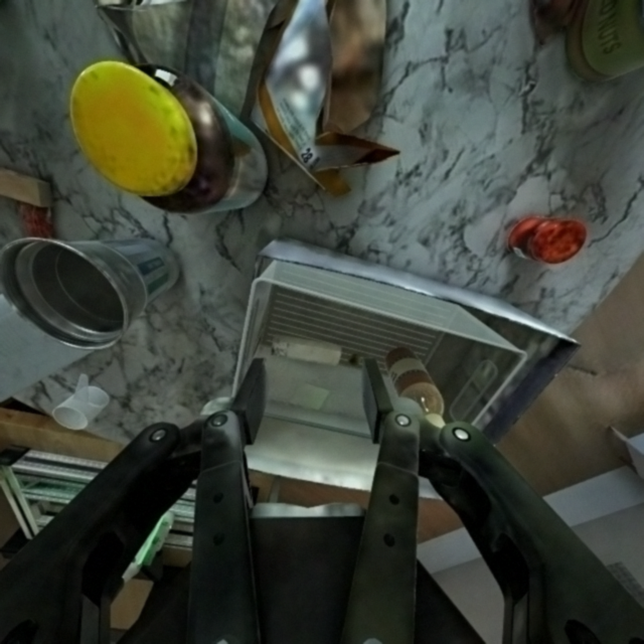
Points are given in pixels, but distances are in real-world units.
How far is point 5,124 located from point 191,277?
0.219 metres

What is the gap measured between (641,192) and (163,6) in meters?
0.480

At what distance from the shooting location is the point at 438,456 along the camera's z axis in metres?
0.085

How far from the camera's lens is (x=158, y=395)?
41.4 cm

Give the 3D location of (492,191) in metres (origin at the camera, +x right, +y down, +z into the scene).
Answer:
(0.191, -0.146, 0.282)

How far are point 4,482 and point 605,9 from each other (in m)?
1.072

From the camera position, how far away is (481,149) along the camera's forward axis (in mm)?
264

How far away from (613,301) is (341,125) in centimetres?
159.9

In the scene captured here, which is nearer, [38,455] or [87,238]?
[87,238]

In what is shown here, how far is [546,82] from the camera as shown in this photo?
240mm

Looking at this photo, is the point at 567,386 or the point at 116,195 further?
the point at 567,386

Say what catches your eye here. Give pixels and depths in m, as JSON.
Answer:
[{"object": "grey tapered container", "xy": [86, 307], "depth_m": 0.257}, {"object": "clear measuring cup", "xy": [70, 418], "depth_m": 0.391}, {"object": "snack bag", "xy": [335, 39], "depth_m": 0.200}]

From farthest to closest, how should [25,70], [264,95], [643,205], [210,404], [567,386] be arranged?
[567,386] > [643,205] > [25,70] > [264,95] > [210,404]

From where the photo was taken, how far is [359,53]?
21.2 cm

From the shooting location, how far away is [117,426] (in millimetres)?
445

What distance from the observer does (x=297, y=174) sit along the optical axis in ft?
0.899

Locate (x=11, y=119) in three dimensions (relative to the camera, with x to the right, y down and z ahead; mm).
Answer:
(-311, -203, 252)

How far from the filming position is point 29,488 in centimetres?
51.5
